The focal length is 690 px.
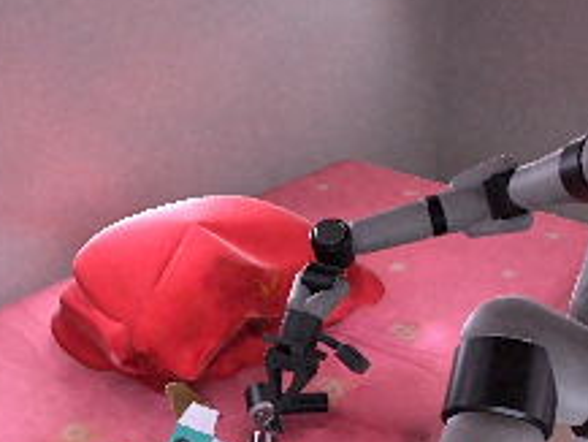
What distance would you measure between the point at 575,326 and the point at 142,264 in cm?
93.7

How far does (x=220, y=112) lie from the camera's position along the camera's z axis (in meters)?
1.985

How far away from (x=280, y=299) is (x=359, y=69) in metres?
1.310

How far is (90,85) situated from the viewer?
1.630m

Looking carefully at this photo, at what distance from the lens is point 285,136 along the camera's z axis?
2229 millimetres

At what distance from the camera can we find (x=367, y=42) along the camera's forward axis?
7.919 ft

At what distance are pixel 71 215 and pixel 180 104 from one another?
0.427m

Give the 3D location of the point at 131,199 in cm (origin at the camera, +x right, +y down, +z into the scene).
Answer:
(-43.6, -5.7, 182.4)

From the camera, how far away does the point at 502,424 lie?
0.457 metres

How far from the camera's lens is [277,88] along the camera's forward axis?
2.137m

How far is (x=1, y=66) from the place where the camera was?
143.4cm

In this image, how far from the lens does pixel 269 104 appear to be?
6.988 ft

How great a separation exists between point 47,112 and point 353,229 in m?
0.902

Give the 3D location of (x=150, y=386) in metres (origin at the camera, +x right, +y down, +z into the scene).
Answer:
(-0.275, 0.308, 1.264)

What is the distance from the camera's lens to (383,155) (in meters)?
2.693

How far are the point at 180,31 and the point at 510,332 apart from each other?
149.6cm

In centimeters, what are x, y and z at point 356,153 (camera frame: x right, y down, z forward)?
(23.0, -25.1, 255.0)
